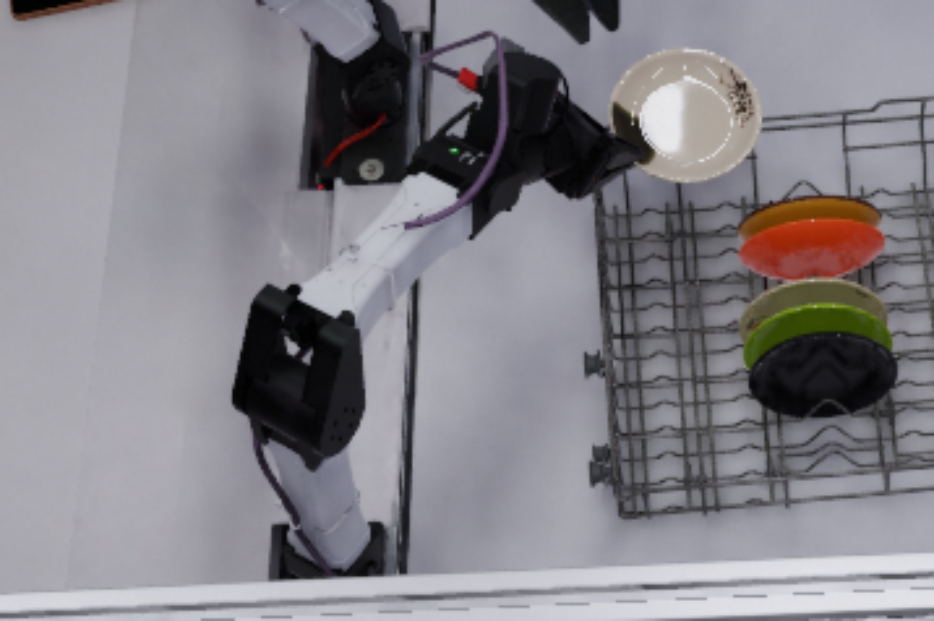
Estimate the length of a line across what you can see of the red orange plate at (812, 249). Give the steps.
True size ≈ 15.0 cm
Opposite edges: (738, 254), (883, 244)
Apparent size = √((883 - 738)² + (254 - 244)²) = 145 px
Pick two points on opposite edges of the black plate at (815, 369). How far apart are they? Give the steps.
True size ≈ 15.1 cm
Opposite edges: (748, 374), (897, 374)
Apparent size = 897 - 748 = 149 px
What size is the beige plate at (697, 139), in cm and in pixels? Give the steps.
True size ≈ 15.3 cm
Opposite edges: (607, 114), (761, 114)
Apparent size = 761 - 607 = 154 px
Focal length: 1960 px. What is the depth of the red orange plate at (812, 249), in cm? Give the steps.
Distance = focal length × true size / apparent size = 1960 × 15.0 / 145 = 202.8 cm
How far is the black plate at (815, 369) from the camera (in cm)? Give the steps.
Distance = focal length × true size / apparent size = 1960 × 15.1 / 149 = 198.6 cm
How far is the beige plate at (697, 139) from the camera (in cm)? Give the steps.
Distance = focal length × true size / apparent size = 1960 × 15.3 / 154 = 194.7 cm
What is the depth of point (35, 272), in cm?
212.8
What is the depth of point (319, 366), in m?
1.582
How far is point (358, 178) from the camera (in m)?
2.162
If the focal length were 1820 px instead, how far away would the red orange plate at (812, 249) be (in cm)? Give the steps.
Distance = focal length × true size / apparent size = 1820 × 15.0 / 145 = 188.3 cm
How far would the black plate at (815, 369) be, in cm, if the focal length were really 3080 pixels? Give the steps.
Distance = focal length × true size / apparent size = 3080 × 15.1 / 149 = 312.1 cm
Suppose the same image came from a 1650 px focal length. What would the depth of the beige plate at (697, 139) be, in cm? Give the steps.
Distance = focal length × true size / apparent size = 1650 × 15.3 / 154 = 163.9 cm
